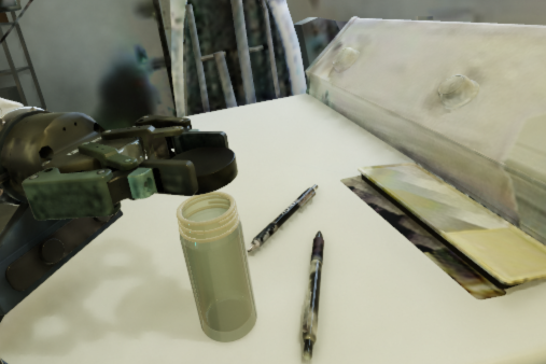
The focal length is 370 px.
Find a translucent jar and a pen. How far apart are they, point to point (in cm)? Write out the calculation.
Translucent jar: at (211, 262), depth ≈ 25.3 cm
Pen: at (313, 285), depth ≈ 30.5 cm
Difference in the image plane ≈ 9.1 cm
Depth difference = 30.5 - 25.3 = 5.2 cm
Straight-line distance = sqrt(difference in the image plane^2 + depth difference^2) = sqrt(9.1^2 + 5.2^2) = 10.5 cm
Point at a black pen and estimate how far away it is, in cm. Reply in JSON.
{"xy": [287, 215], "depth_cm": 41.1}
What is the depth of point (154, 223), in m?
0.458
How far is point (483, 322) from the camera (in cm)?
26.1
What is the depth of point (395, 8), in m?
1.199
